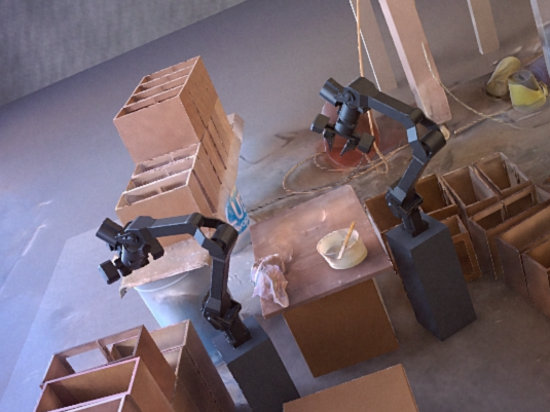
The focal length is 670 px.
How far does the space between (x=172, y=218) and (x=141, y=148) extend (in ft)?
3.066

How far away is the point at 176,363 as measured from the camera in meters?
1.973

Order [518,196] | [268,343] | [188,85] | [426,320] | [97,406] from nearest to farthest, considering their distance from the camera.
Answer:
[97,406]
[268,343]
[426,320]
[518,196]
[188,85]

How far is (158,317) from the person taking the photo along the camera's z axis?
2373mm

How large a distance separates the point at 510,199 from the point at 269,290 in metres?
0.919

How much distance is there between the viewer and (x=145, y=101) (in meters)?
2.626

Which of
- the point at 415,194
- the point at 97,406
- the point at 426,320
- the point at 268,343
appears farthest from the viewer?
the point at 426,320

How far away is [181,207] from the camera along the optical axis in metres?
2.295

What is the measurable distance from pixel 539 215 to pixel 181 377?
1.244m

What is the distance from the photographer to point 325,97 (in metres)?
1.913

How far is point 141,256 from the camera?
1.859 meters

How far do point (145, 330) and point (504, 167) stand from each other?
155.8 cm

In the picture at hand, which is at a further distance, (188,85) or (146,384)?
(188,85)

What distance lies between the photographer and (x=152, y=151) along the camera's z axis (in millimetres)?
2596

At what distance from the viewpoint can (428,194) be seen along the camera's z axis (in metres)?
2.657

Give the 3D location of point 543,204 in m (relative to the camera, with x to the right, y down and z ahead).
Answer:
(0.881, -0.003, 2.201)

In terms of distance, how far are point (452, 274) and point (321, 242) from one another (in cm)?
41.5

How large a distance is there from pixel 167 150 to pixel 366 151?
0.940 meters

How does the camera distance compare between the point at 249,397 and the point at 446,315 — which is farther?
the point at 446,315

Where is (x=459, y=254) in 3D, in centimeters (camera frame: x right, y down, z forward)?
(66.1, 17.4, 240.3)

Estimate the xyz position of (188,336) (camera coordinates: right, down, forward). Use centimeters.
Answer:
(-25.9, 39.1, 199.9)

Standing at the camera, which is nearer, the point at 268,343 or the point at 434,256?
the point at 268,343

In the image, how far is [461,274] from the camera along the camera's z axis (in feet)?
6.754
